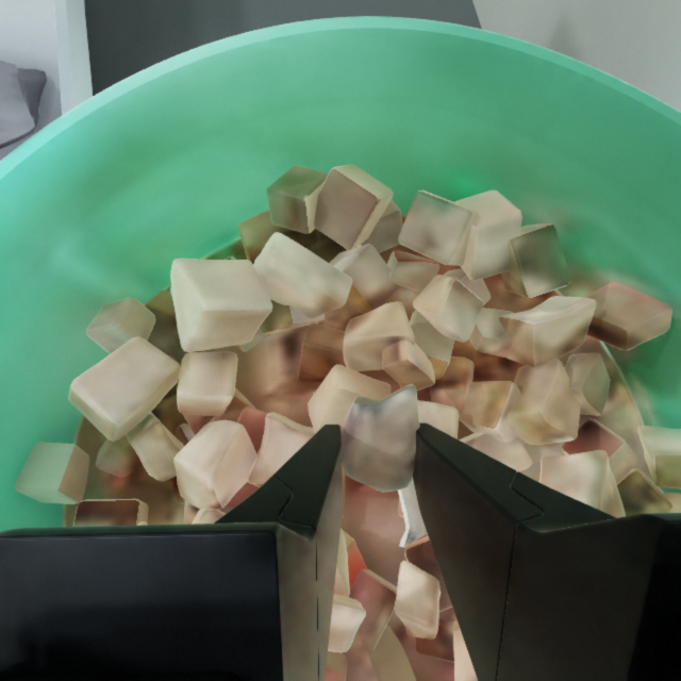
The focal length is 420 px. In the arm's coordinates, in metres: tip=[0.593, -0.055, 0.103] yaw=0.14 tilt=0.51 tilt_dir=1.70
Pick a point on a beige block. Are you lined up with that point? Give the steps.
Beige block: pixel (624, 313)
Going straight down, the gripper lands at: (359, 443)
Error right in the picture ≈ 0.107 m
Error up in the picture ≈ 0.049 m
Picture right, in the arm's axes = (cos(yaw), sin(yaw)) = (cos(0.14), sin(0.14)) = (0.990, 0.140)
Picture up, in the arm's axes = (-sin(yaw), cos(yaw)) = (-0.140, 0.990)
Move = error right × picture right + error up × picture up = 0.107 × (0.990, 0.140) + 0.049 × (-0.140, 0.990) = (0.099, 0.063) m
Goal = tip + move = (0.593, -0.055) + (0.099, 0.063) = (0.692, 0.008) m
Length of the move = √(0.099² + 0.063²) = 0.117 m
Lined up (within 0.02 m)? 0.117 ≥ 0.02, so no
